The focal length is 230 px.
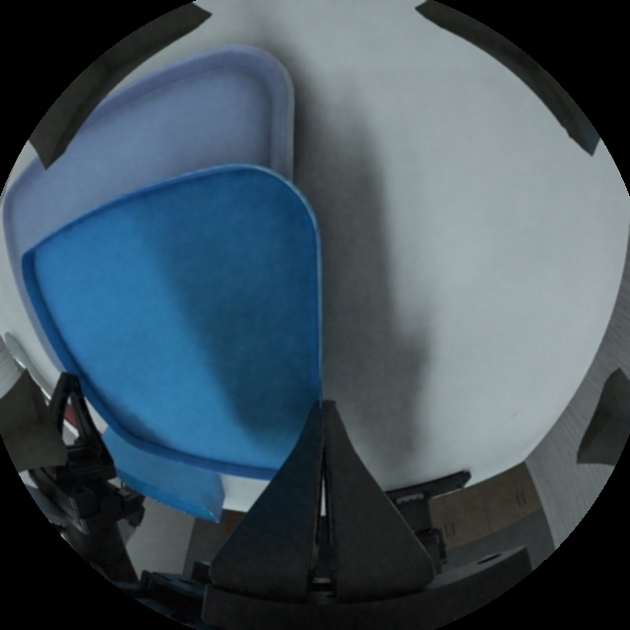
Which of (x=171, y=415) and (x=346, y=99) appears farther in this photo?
(x=171, y=415)

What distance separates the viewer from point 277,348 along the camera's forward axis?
0.084m

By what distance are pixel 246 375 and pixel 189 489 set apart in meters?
0.236

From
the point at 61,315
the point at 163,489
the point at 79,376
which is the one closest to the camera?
the point at 61,315

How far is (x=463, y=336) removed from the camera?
0.117 m

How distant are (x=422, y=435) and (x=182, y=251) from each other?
21.8 cm

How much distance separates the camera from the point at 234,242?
0.210 ft

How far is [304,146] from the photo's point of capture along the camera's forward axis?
0.244 ft

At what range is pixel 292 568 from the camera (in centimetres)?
2.4

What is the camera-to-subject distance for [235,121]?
66 millimetres

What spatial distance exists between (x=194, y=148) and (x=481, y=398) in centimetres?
24.6

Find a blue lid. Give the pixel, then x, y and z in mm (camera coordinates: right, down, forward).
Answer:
(237, 258), at (-24, -17, 67)

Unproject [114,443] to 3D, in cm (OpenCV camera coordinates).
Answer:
(-26.3, 16.9, 18.9)

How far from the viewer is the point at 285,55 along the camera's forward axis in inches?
2.02

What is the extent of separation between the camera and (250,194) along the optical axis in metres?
0.057

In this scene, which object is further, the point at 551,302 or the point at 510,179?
the point at 551,302

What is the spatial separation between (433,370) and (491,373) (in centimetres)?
5.7

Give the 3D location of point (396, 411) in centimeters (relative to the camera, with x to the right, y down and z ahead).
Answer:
(5.9, 7.1, 15.2)
